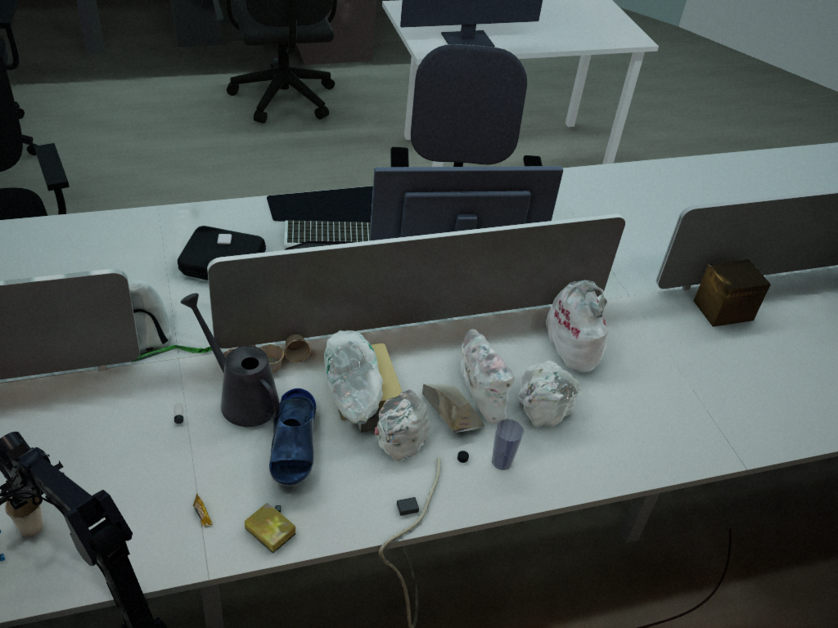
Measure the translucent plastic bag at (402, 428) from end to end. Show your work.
True size ≈ 15.9 cm
Edge pixels: (397, 396), (408, 457)
Size in pixels = √((408 - 397)² + (457 - 396)²) = 62 px
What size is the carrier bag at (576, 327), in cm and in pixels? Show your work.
True size ≈ 26.0 cm
Edge pixels: (574, 281), (579, 372)
Size in pixels = √((579 - 574)² + (372 - 281)²) = 91 px
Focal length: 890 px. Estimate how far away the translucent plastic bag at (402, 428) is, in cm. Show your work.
Depth = focal length × true size / size in pixels = 890 × 15.9 / 62 = 228.2 cm
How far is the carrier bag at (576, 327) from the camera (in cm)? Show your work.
Depth = focal length × true size / size in pixels = 890 × 26.0 / 91 = 254.3 cm
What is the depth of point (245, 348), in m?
2.280
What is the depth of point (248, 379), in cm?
221.8
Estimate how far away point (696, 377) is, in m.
2.596
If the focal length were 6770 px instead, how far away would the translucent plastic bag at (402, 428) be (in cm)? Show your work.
Depth = focal length × true size / size in pixels = 6770 × 15.9 / 62 = 1736.2 cm
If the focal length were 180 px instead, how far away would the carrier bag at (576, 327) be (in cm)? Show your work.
Depth = focal length × true size / size in pixels = 180 × 26.0 / 91 = 51.4 cm
